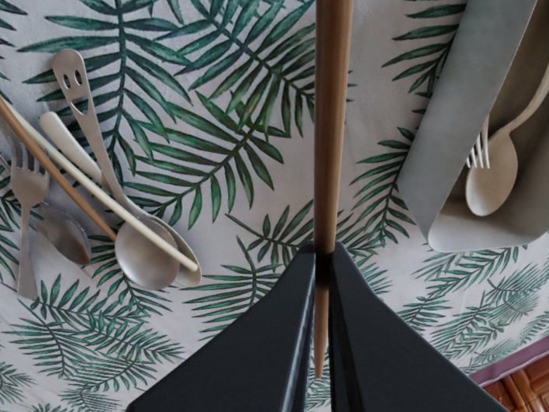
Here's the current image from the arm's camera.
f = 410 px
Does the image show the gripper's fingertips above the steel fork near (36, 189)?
No
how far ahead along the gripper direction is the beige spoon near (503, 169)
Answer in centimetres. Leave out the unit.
18.0
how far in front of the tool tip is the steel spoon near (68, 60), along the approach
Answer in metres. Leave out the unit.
0.095
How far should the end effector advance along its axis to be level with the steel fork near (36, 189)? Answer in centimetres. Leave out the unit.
9.2
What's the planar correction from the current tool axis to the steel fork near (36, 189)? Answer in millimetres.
183 to the left; 40 down
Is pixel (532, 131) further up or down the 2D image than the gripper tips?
Up
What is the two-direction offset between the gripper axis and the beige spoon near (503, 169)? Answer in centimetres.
14.0 to the right; 7.5 down
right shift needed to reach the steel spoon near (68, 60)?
No
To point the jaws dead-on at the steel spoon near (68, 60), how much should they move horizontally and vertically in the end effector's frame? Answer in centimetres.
13.4 to the left; 3.8 up
